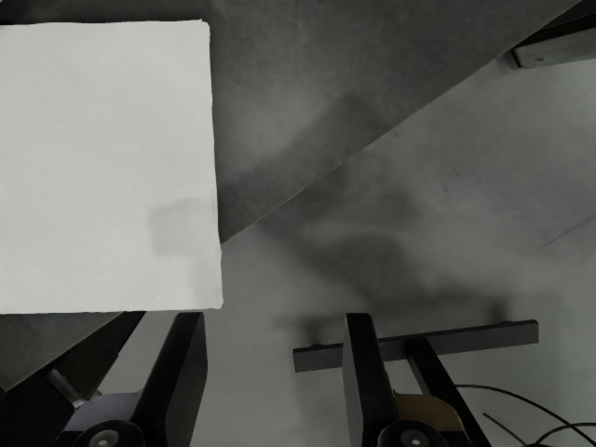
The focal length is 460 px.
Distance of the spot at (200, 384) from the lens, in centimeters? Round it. 12
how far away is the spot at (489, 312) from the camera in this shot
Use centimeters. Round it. 121
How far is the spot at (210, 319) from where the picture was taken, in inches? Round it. 47
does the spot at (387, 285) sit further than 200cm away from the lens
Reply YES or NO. NO
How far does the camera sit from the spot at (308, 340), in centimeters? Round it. 122
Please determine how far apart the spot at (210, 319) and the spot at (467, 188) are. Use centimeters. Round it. 73
